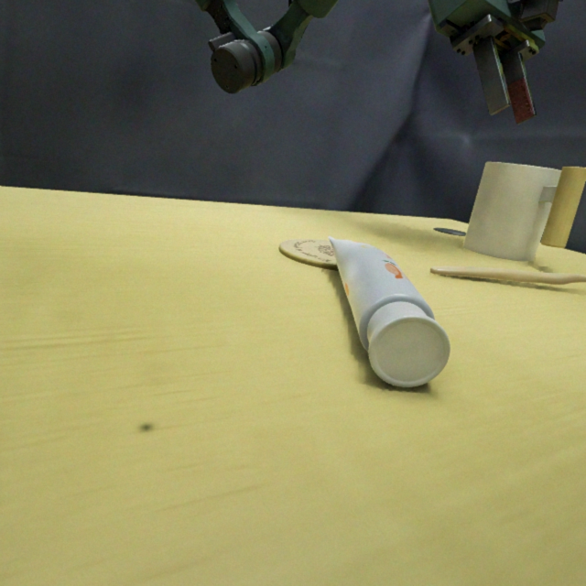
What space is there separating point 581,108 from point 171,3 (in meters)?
0.873

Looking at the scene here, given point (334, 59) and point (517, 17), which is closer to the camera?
point (517, 17)

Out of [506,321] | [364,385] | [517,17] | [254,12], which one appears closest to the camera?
[364,385]

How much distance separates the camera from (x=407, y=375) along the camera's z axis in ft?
0.510

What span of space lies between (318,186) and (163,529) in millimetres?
1123

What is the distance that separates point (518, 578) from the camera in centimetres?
8.9

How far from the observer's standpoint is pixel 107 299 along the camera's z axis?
8.03 inches

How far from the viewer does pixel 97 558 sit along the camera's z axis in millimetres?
81

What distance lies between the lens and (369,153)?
117.5cm

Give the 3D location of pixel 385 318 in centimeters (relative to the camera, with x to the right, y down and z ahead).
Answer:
(3.7, 1.0, 15.5)

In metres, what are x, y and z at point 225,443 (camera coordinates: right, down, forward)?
(-0.020, 0.045, 0.117)

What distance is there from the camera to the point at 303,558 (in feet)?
0.283

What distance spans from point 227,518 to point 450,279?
11.64 inches

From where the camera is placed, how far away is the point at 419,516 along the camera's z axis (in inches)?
3.98

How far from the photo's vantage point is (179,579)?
7.9 centimetres

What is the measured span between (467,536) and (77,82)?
103.3 cm

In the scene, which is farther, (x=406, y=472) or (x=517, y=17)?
(x=517, y=17)
